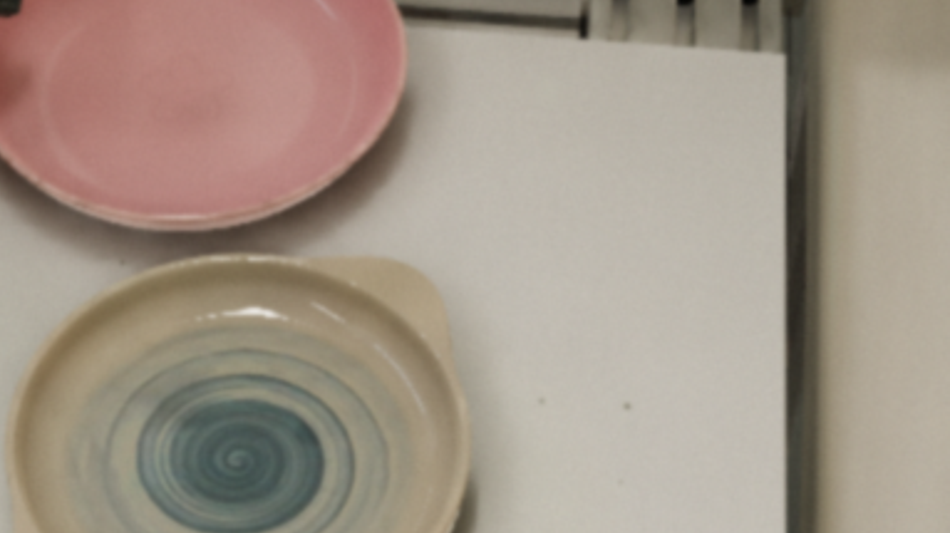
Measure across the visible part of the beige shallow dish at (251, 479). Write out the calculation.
True size ≈ 18.7 cm
Edge pixels: (5, 454), (471, 454)
Size in pixels = 471 - 5 = 466 px
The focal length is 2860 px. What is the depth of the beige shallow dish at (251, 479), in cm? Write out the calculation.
Distance = focal length × true size / size in pixels = 2860 × 18.7 / 466 = 114.8 cm
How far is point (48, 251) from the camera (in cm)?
125.3
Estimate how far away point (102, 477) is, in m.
1.158
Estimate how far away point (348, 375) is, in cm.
118.7
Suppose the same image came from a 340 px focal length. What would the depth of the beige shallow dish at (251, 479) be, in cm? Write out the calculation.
Distance = focal length × true size / size in pixels = 340 × 18.7 / 466 = 13.6 cm
